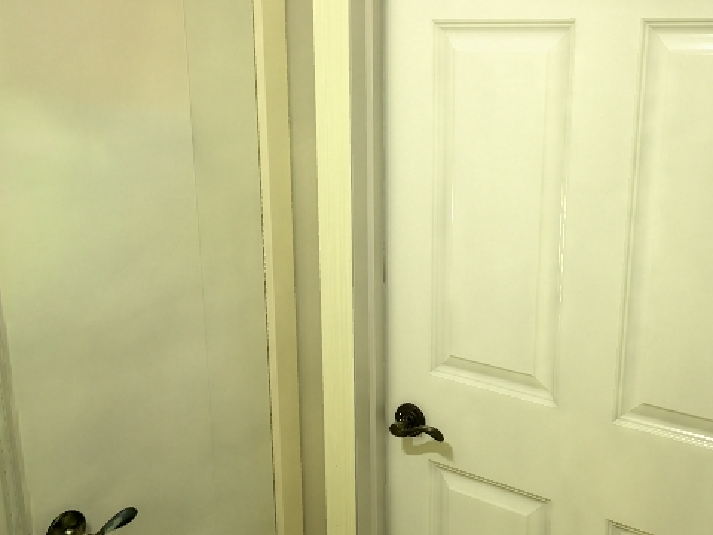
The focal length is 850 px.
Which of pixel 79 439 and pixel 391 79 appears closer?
pixel 79 439

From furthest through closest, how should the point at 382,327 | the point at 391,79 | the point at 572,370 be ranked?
1. the point at 382,327
2. the point at 391,79
3. the point at 572,370

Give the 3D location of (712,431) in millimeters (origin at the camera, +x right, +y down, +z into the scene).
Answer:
(531, 245, 1236)

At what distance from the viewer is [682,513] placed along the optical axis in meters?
1.284

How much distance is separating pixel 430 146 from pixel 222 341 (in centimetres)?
49.0

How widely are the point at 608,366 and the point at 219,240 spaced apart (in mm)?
669

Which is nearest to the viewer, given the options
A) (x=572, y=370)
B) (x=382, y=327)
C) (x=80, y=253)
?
(x=80, y=253)

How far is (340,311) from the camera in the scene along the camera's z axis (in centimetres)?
151.5

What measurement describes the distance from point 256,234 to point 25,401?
482 millimetres

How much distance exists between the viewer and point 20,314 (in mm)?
1167

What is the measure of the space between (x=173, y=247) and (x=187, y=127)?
191mm

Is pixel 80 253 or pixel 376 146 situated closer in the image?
pixel 80 253

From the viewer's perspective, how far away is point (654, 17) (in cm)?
114.7

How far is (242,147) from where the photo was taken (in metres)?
1.443

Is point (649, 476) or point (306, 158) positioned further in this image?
point (306, 158)

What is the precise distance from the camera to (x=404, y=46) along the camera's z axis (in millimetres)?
1409

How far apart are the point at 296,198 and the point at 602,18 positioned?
616mm

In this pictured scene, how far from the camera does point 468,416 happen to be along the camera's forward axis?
149.8 cm

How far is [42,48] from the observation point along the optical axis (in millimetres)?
1130

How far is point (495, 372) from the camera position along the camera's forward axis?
1.449m

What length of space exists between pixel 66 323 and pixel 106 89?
33.6 cm

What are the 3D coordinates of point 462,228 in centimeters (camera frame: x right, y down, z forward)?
(17.9, -6.6, 141.8)

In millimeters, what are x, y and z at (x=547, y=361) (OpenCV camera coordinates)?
(316, 156, 1384)
